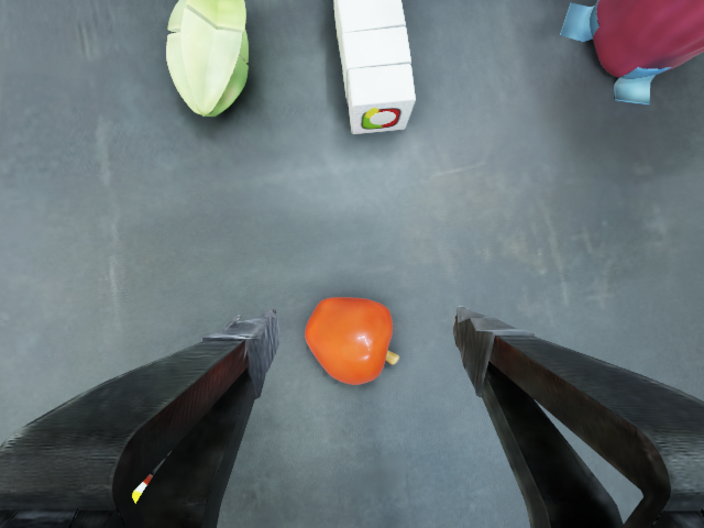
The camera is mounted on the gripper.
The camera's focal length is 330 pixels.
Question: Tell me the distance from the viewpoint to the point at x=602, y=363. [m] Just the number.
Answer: 0.076

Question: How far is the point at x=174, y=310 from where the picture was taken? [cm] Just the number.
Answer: 21.4

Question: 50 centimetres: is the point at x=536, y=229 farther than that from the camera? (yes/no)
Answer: No

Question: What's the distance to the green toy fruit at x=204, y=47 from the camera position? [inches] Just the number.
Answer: 7.5

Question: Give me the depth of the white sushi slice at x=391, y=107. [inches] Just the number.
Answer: 7.6

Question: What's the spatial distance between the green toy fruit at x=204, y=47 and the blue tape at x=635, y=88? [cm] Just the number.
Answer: 28.4

